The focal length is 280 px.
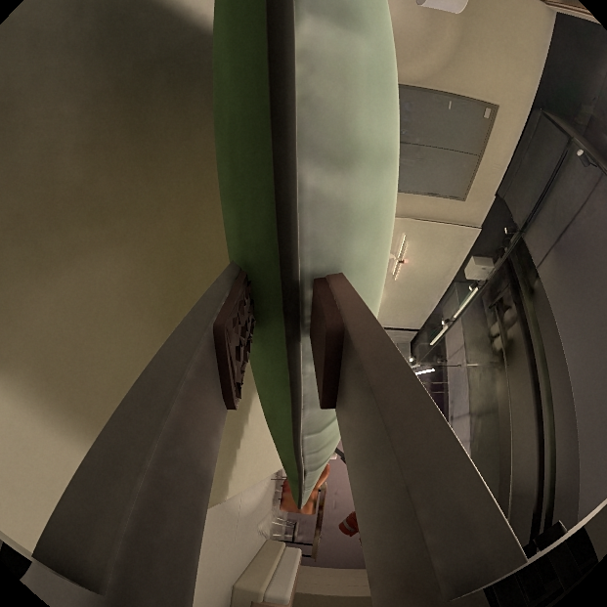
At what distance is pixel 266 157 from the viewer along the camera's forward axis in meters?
0.045

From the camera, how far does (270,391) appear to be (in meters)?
0.107

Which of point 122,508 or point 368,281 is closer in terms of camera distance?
point 122,508

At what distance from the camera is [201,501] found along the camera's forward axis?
0.030m

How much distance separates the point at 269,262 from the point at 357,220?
0.074 ft

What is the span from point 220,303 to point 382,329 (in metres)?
0.029

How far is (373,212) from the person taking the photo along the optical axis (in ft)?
0.222

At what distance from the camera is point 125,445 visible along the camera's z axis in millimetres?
20

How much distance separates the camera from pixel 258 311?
0.075 m

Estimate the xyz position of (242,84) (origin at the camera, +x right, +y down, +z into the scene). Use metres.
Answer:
(-0.010, -0.037, 0.036)

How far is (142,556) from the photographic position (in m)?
0.013

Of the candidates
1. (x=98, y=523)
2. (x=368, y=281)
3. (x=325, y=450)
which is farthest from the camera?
(x=325, y=450)

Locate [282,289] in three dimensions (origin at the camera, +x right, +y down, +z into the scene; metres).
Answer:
(-0.005, -0.003, 0.062)

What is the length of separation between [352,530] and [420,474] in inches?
43.08

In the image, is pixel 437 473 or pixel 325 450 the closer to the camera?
pixel 437 473

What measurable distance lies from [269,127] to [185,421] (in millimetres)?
46

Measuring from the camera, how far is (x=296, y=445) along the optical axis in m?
0.130

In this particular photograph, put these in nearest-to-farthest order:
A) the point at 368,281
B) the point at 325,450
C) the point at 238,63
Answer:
the point at 238,63
the point at 368,281
the point at 325,450

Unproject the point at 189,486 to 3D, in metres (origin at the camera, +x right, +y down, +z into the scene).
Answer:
(-0.014, 0.022, 0.026)

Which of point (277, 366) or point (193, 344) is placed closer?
point (193, 344)

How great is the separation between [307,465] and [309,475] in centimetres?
3.0

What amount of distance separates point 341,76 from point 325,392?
0.057 metres

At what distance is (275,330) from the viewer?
0.256ft
